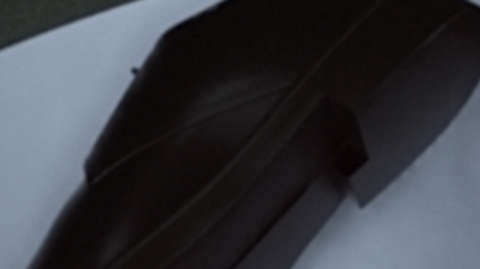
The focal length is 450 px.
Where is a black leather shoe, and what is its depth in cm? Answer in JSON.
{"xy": [211, 195], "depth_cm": 15.0}
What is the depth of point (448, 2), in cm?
14.7
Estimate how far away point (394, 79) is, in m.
0.143
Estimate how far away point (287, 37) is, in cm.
16.3
